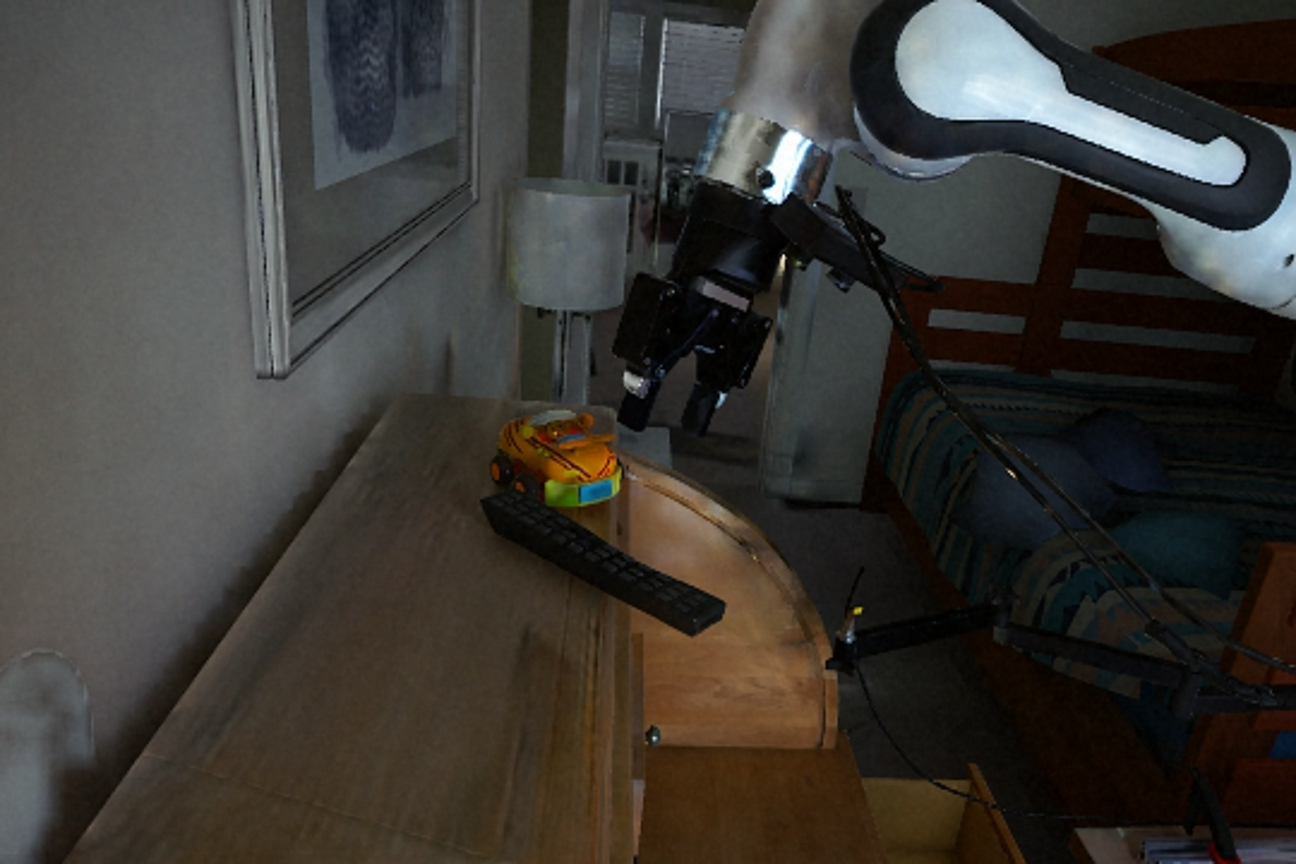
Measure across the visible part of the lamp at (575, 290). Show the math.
Real size ≈ 24.1 cm
Edge pixels: (506, 286), (623, 294)
Apparent size = √((623 − 506)² + (294 − 286)²) = 117 px
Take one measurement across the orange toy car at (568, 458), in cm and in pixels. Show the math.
Real size ≈ 11.0 cm
Edge pixels: (492, 458), (616, 458)
Apparent size = 616 − 492 = 124 px
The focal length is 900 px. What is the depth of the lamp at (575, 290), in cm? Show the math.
Depth = focal length × real size / apparent size = 900 × 24.1 / 117 = 185.4 cm
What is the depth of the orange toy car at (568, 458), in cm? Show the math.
Depth = focal length × real size / apparent size = 900 × 11.0 / 124 = 79.8 cm
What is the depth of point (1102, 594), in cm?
196.5
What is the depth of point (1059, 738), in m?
2.139
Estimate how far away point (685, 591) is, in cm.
62.8
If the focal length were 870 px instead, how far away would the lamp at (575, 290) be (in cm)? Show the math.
Depth = focal length × real size / apparent size = 870 × 24.1 / 117 = 179.2 cm
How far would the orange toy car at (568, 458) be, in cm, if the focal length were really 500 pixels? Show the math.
Depth = focal length × real size / apparent size = 500 × 11.0 / 124 = 44.4 cm
